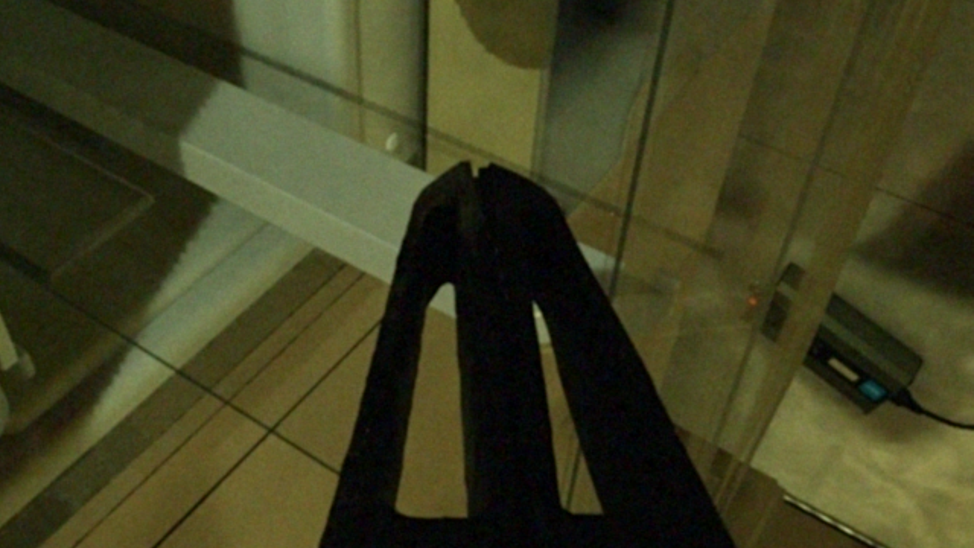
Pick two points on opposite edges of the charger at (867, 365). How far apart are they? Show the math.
Actual span: about 10.4 cm
Edges: (844, 396), (891, 335)
Span in pixels = sqrt((891 - 844)^2 + (396 - 335)^2) = 77 px
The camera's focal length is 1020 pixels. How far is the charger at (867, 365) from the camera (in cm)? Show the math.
Depth = focal length * actual span / span in pixels = 1020 * 10.4 / 77 = 137.8 cm
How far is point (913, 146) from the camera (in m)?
1.165
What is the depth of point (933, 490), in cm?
143.7
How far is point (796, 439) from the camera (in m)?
1.542
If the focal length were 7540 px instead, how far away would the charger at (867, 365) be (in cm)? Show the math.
Depth = focal length * actual span / span in pixels = 7540 * 10.4 / 77 = 1018.4 cm
